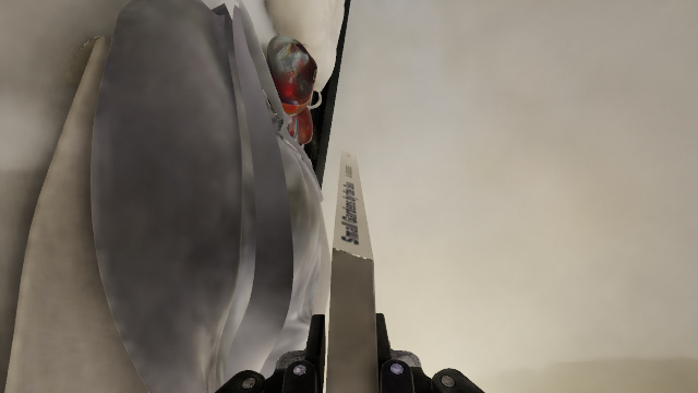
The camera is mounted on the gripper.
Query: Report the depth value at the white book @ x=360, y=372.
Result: ~12.9 cm.
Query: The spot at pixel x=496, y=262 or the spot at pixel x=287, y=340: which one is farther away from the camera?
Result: The spot at pixel x=496, y=262.
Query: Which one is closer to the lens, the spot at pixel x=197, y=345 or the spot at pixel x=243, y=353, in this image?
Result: The spot at pixel x=197, y=345.
